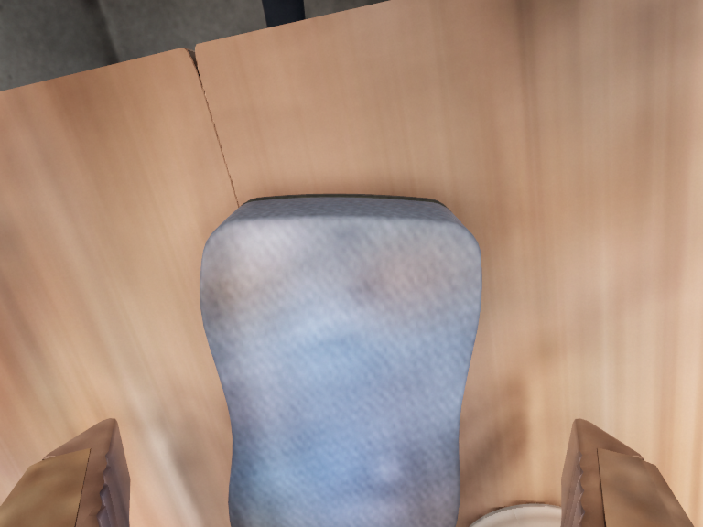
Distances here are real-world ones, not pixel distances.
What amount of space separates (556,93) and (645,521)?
108mm

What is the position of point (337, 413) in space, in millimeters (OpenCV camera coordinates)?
(-4, 43, 129)

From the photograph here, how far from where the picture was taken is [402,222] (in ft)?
0.362

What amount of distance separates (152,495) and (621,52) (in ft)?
0.745

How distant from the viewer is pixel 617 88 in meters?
0.130

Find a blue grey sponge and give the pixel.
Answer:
(340, 309)

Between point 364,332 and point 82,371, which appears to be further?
point 82,371

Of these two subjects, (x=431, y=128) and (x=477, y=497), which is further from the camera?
(x=477, y=497)

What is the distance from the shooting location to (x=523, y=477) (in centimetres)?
17.9

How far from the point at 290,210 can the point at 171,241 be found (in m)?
0.052

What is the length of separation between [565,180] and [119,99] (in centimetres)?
13.6

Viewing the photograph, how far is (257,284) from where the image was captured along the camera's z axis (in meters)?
0.115

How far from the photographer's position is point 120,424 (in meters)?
0.170

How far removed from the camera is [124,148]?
0.135 m

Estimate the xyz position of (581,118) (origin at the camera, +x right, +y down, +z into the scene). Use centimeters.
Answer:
(6.8, -4.3, 13.2)

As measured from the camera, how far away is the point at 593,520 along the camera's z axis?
0.081 meters

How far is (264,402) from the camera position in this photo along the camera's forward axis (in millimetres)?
128

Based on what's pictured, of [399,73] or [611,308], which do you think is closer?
[399,73]
